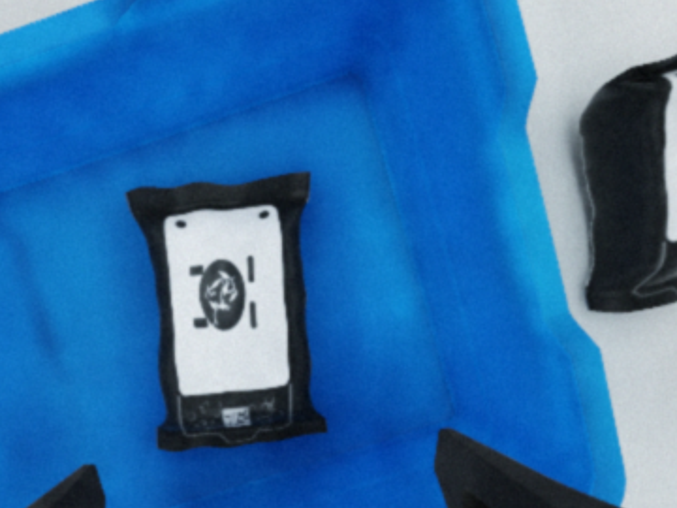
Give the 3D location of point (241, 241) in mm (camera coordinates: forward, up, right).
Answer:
(190, 5, -45)

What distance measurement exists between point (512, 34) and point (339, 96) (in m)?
0.086

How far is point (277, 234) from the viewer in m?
0.194

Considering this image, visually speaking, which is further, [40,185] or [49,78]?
[40,185]

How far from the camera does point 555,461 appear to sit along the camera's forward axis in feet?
0.595

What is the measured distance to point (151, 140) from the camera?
20.8 centimetres

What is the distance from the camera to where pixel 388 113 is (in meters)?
0.221

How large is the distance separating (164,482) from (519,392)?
179mm

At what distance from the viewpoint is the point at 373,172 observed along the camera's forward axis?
0.762 feet

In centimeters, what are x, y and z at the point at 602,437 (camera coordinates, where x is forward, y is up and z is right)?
(16.8, -6.7, 9.2)

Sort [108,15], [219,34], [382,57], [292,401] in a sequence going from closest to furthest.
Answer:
1. [108,15]
2. [219,34]
3. [292,401]
4. [382,57]

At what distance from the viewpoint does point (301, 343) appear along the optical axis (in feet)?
0.642

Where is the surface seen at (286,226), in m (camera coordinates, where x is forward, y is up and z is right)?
(0.196, 0.011, -0.025)

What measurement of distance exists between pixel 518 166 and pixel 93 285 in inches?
7.59

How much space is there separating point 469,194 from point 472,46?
2.00 inches

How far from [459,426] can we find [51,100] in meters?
0.239

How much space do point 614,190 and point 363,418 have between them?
15.9 cm

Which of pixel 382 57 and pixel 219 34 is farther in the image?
pixel 382 57

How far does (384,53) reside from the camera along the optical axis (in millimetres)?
211

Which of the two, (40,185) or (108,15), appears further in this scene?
(40,185)

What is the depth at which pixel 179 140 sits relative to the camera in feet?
0.697

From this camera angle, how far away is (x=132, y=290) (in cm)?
20.4

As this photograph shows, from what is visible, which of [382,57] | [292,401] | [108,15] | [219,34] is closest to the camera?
[108,15]
